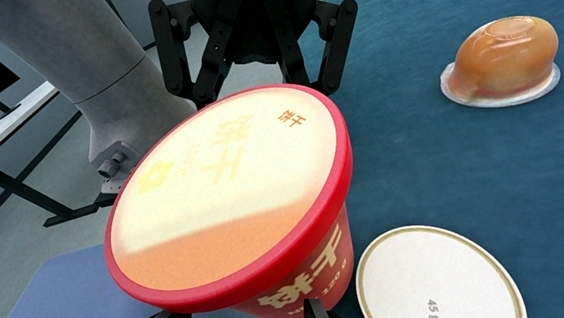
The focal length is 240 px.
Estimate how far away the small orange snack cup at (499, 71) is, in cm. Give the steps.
Physical size: about 7.9 cm
Edges: (497, 20), (501, 107)
Apparent size = sqrt((501 - 497)^2 + (107 - 20)^2) = 87 px
Distance from the camera = focal length * physical size / apparent size = 240 * 7.9 / 87 = 21.8 cm
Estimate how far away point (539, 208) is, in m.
0.167
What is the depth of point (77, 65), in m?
0.254
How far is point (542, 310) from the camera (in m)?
0.138
